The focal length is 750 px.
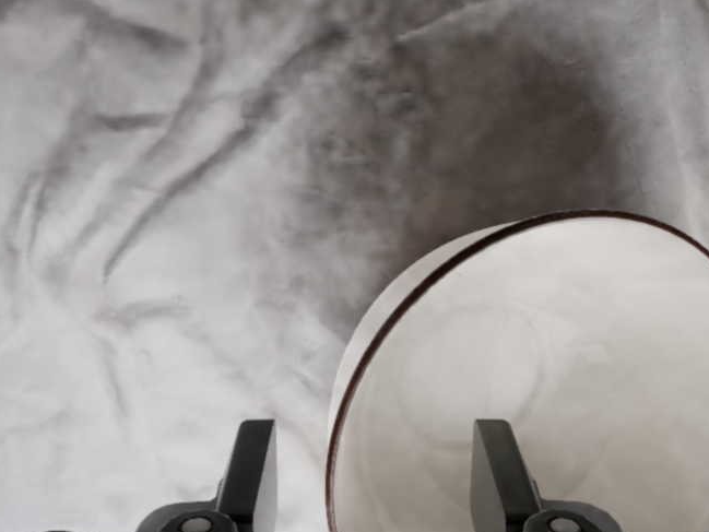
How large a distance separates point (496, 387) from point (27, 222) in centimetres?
13.4

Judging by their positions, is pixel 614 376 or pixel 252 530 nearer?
pixel 252 530

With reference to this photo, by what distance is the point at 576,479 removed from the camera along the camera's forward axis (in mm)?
215

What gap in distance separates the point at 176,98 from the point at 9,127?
0.039 meters

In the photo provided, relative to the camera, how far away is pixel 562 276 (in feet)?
0.664

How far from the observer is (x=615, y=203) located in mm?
225

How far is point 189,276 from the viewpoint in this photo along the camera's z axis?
7.72 inches

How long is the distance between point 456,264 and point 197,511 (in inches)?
2.64

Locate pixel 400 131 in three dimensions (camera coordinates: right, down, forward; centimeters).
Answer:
(1.2, -3.6, 20.3)

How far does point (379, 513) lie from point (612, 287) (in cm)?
8.4

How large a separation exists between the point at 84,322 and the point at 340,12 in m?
0.101

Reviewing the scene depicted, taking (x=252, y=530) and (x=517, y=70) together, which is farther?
(x=517, y=70)

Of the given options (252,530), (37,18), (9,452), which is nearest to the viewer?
(252,530)

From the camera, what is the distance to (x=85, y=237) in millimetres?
186

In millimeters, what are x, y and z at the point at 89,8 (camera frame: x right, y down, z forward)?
(-62, -60, 175)

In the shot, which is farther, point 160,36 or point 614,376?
point 614,376

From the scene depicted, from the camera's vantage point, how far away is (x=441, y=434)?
21.6cm

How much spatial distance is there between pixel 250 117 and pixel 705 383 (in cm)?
13.4

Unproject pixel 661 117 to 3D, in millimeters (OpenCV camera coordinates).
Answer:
(91, -44, 223)

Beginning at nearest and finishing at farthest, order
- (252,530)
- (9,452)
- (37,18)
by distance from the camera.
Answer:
(252,530) < (37,18) < (9,452)

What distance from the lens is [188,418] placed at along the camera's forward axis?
205 mm

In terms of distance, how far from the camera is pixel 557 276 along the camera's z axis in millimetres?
203

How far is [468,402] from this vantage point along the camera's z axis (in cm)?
21.8
